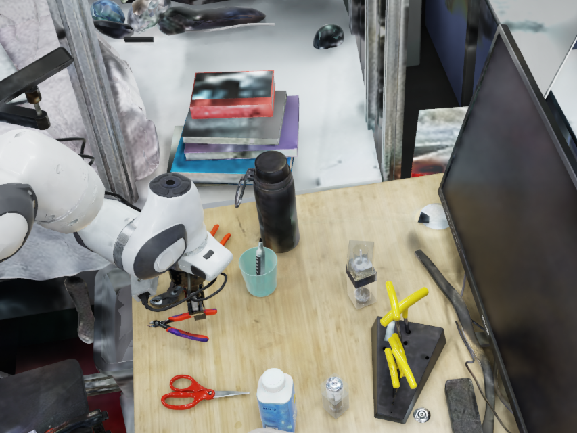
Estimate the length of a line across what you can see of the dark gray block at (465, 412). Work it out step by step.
True size ≈ 5.2 cm
Opposite edges: (449, 415), (478, 410)
Apparent size = √((478 - 449)² + (415 - 410)²) = 29 px
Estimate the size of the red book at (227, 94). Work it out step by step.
True size ≈ 19.5 cm
Opposite edges: (191, 95), (274, 93)
Apparent size = √((274 - 191)² + (95 - 93)²) = 83 px
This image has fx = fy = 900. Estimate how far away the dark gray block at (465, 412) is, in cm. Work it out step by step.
Depth = focal length × true size / apparent size = 900 × 5.2 / 29 = 161.4 cm
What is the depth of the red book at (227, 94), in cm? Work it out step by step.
Depth = focal length × true size / apparent size = 900 × 19.5 / 83 = 211.4 cm
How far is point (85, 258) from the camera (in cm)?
213.4
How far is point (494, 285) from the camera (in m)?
1.634
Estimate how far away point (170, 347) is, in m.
1.753
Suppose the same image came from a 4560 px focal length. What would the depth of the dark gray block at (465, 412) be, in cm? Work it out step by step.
Depth = focal length × true size / apparent size = 4560 × 5.2 / 29 = 817.7 cm
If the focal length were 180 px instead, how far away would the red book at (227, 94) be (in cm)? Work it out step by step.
Depth = focal length × true size / apparent size = 180 × 19.5 / 83 = 42.3 cm
